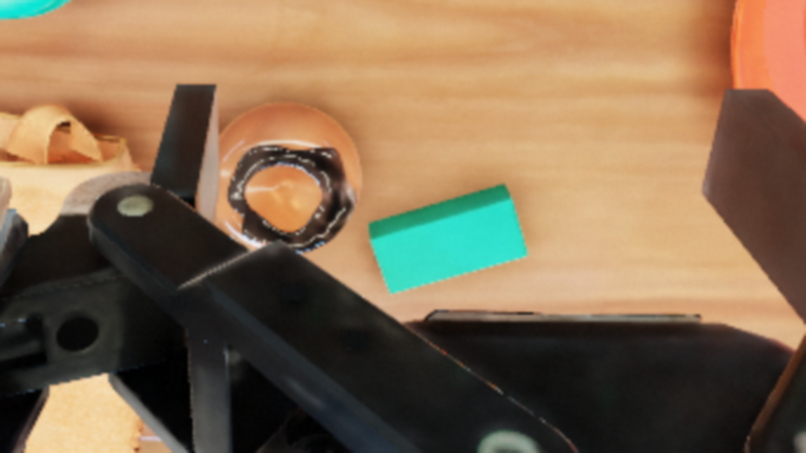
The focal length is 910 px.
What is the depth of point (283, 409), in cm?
10.3
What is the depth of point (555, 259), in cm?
39.1
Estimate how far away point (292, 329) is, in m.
0.086
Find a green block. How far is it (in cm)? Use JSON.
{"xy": [407, 238], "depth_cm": 37.1}
